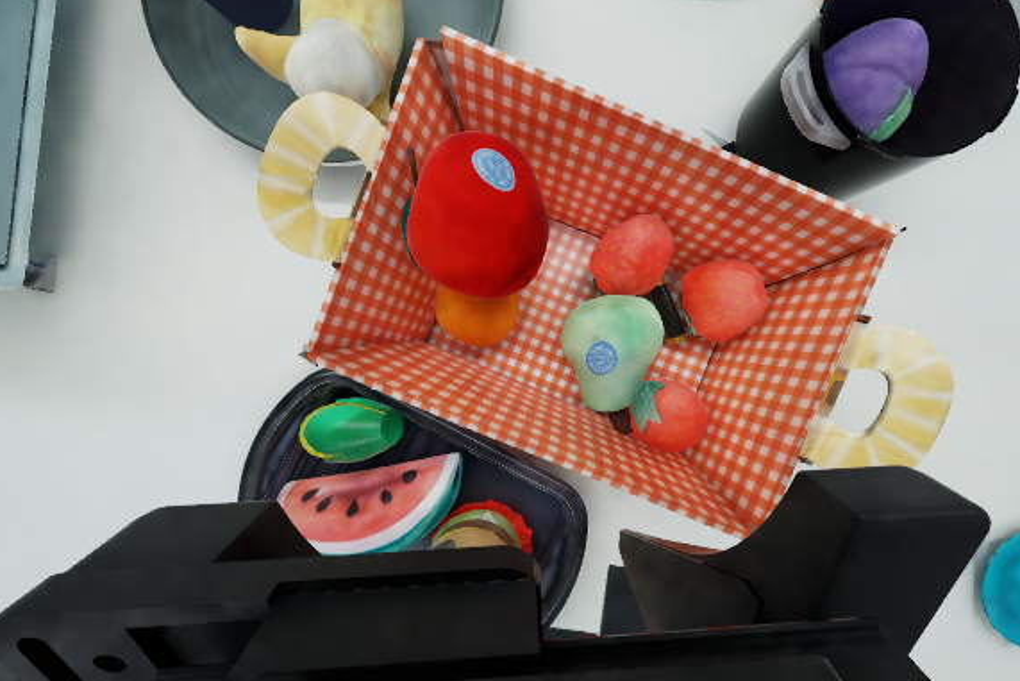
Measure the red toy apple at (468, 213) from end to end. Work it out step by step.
Actual size: about 7.4 cm
Opposite edges: (404, 207), (548, 221)
Size in the image = sqrt((548 - 404)^2 + (221 - 207)^2) = 145 px
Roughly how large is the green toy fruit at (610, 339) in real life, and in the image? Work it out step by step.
Actual size: about 8.0 cm
Opposite edges: (587, 406), (626, 294)
Size in the image = sqrt((626 - 587)^2 + (406 - 294)^2) = 119 px
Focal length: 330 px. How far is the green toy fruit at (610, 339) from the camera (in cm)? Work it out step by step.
Depth = focal length * actual size / size in the image = 330 * 8.0 / 119 = 22.2 cm
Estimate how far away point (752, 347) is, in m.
0.22
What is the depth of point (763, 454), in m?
0.19
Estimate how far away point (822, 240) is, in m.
0.19
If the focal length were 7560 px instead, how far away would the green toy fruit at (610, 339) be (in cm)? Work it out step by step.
Depth = focal length * actual size / size in the image = 7560 * 8.0 / 119 = 508.2 cm
